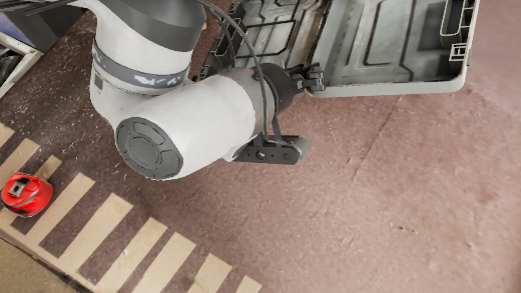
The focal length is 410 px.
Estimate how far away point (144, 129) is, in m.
0.381
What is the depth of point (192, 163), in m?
0.408
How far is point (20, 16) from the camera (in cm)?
117.8
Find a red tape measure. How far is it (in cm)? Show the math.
Location: (20, 187)
Edge pixels: (16, 214), (35, 176)
Span in the image = √((35 - 16)² + (214 - 176)²) = 42 px
True span ≈ 7.5 cm
Depth = focal length × true span / span in the image = 410 × 7.5 / 42 = 73.2 cm
